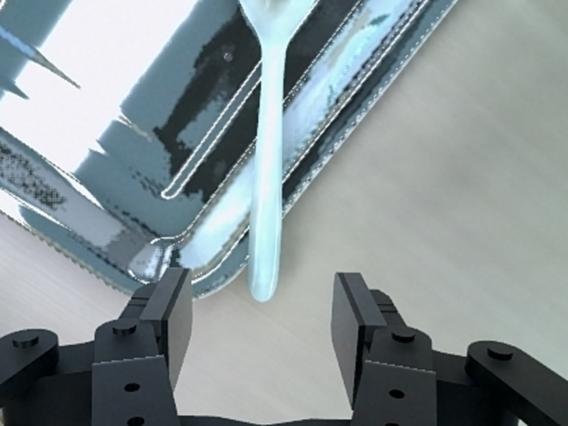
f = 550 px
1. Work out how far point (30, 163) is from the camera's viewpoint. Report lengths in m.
0.21 metres
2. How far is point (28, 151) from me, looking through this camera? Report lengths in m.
0.21 metres
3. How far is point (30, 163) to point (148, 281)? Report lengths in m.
0.07 metres
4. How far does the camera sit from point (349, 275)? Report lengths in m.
0.15 metres
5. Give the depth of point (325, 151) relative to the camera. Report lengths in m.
0.20 metres
